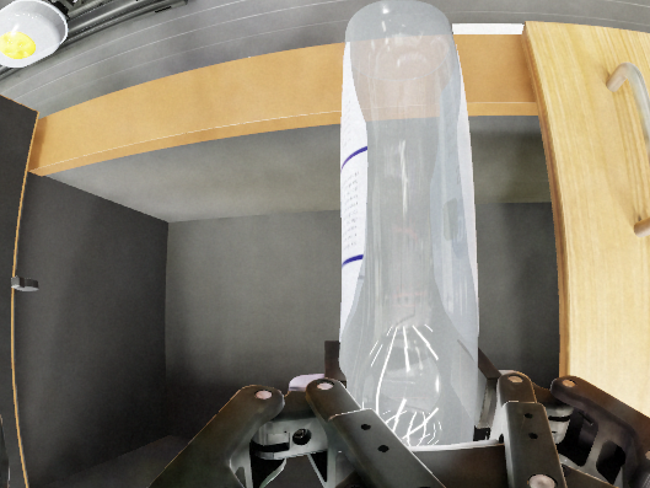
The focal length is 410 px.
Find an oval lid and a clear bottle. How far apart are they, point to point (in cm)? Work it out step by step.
Oval lid: at (30, 32), depth ≈ 58.3 cm
Clear bottle: at (415, 317), depth ≈ 11.3 cm
Difference across the image ≈ 81.5 cm
Depth difference = 58.3 - 11.3 = 47.0 cm
Total distance = sqrt(difference across the image^2 + depth difference^2) = sqrt(81.5^2 + 47.0^2) = 94.1 cm
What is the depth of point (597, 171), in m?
0.205
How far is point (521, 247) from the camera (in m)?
0.481
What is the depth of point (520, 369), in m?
0.462
